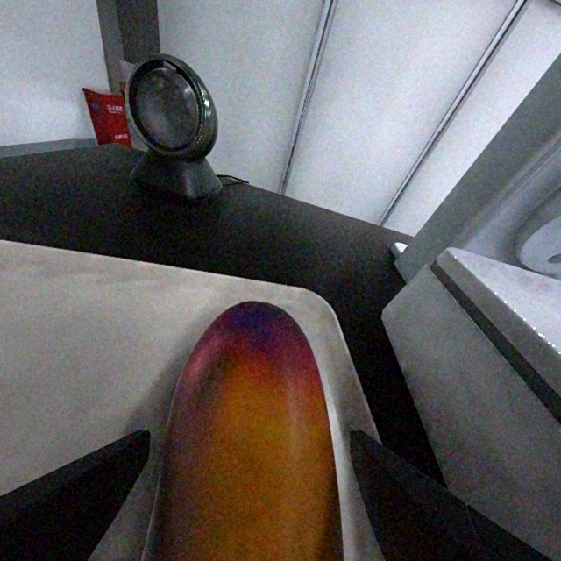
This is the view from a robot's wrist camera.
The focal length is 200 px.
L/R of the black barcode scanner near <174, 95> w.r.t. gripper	Left.
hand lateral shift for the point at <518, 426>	105 millimeters right.
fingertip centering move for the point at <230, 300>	31 millimeters left / 51 millimeters up.
